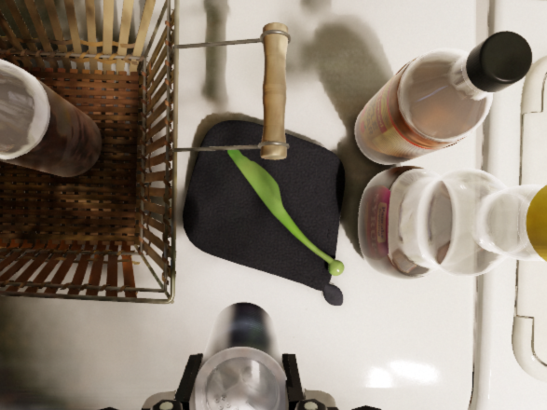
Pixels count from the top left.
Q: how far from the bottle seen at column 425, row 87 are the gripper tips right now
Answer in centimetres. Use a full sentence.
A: Measured at the fingertips, my distance to the bottle seen at column 425, row 87 is 21.2 centimetres.
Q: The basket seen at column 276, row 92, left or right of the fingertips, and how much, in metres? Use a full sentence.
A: The off-center distance of the basket seen at column 276, row 92 from the gripper centerline is 0.021 metres right.
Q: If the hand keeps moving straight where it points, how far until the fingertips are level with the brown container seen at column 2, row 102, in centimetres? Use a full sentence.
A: The forward offset of the brown container seen at column 2, row 102 from the gripper's fingertips along the tool axis is 8.0 centimetres.
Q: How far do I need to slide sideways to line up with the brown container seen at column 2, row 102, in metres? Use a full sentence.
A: Centering the tool tip on the brown container seen at column 2, row 102 calls for a sideways translation of 0.149 metres left.
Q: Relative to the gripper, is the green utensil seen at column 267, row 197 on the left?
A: No.
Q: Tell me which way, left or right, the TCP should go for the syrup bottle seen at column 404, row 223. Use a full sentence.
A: The syrup bottle seen at column 404, row 223 is positioned to the gripper's right.
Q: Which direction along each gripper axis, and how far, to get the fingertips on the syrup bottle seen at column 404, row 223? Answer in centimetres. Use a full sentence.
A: The fingertips will meet the syrup bottle seen at column 404, row 223 after a gripper-frame move of 11.6 centimetres right, 5.0 centimetres up and 11.4 centimetres forward.
